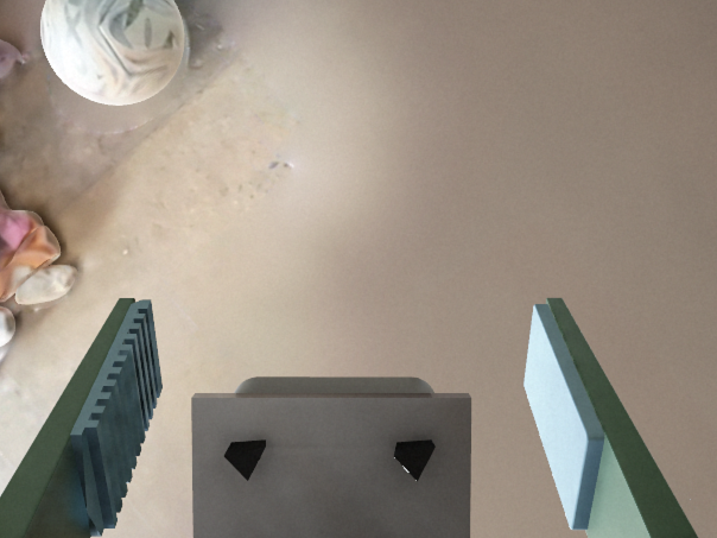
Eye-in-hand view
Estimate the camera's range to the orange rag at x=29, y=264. roughly 51.1 inches
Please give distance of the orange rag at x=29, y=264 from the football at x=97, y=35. roughly 17.1 inches
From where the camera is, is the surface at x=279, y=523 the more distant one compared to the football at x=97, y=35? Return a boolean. false
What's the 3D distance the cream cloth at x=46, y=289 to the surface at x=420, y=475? roughly 51.1 inches
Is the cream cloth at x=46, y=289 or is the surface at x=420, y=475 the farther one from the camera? the cream cloth at x=46, y=289
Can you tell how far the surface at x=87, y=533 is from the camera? roughly 5.8 inches
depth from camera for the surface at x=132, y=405 roughly 6.4 inches
